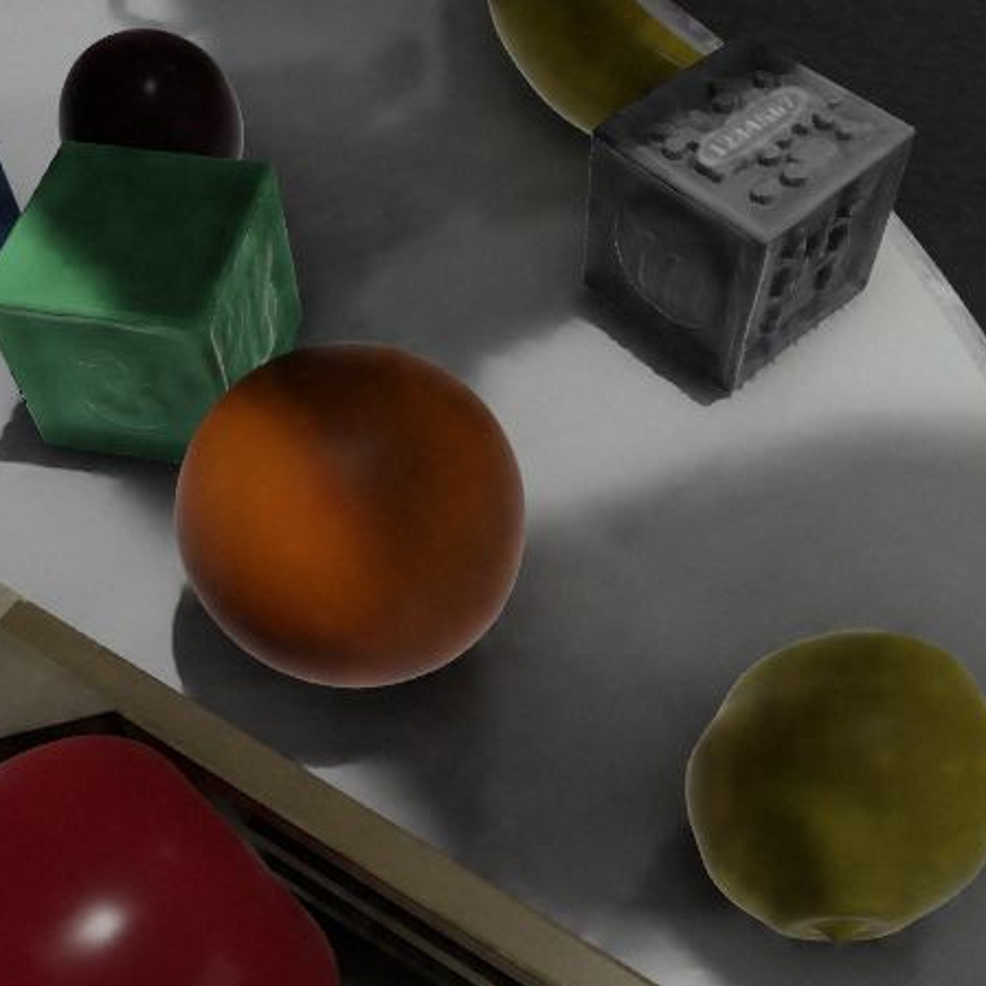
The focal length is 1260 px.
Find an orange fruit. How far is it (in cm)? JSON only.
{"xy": [387, 558], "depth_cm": 22.8}
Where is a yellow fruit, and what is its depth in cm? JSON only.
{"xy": [809, 760], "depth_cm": 21.0}
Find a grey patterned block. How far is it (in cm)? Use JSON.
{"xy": [688, 225], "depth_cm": 29.6}
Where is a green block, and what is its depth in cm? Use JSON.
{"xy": [97, 308], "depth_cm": 27.4}
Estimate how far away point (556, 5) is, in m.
0.362
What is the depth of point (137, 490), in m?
0.312
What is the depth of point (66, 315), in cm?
27.5
